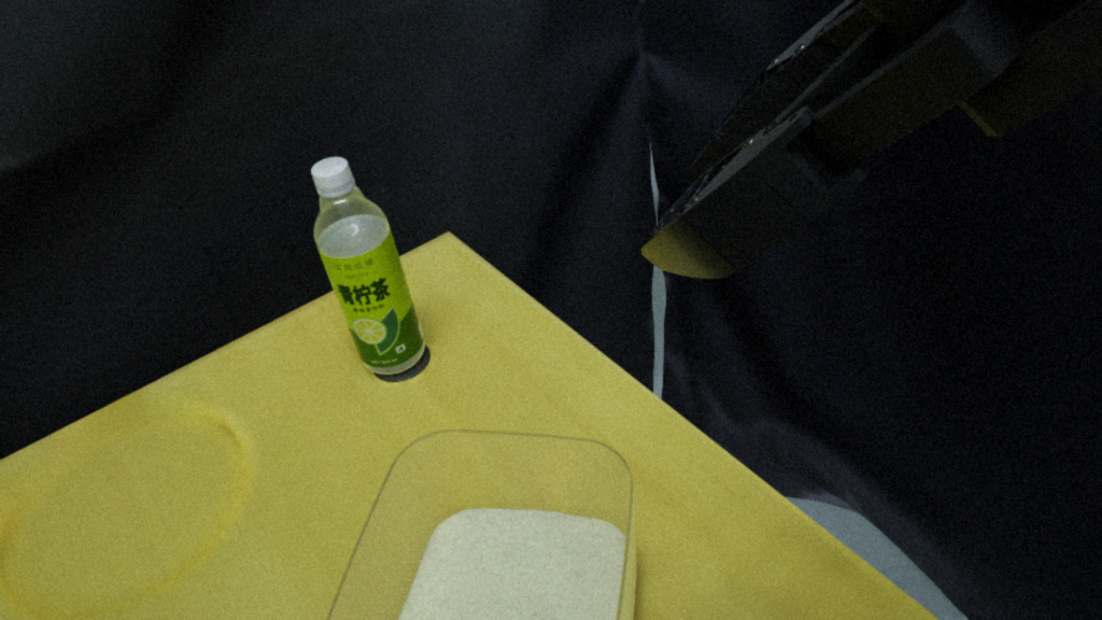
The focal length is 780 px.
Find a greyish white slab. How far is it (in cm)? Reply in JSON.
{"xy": [559, 532], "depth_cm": 56.4}
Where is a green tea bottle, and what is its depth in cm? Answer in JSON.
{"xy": [356, 278], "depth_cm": 66.7}
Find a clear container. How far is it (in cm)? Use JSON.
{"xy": [390, 531], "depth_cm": 52.0}
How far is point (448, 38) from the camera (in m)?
1.000
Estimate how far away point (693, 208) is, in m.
0.248
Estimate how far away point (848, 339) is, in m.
1.218
